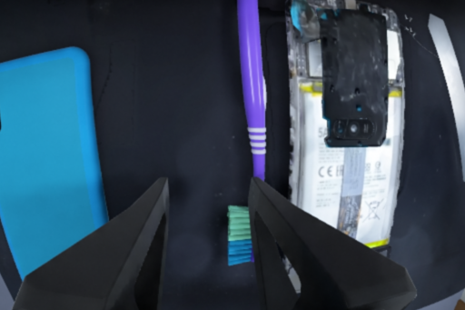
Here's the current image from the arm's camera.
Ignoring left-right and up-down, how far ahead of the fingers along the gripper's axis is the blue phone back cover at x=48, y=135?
1.7 centimetres
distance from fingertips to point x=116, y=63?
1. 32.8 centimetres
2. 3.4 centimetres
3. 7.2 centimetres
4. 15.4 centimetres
3
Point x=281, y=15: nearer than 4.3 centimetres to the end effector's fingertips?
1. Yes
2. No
2
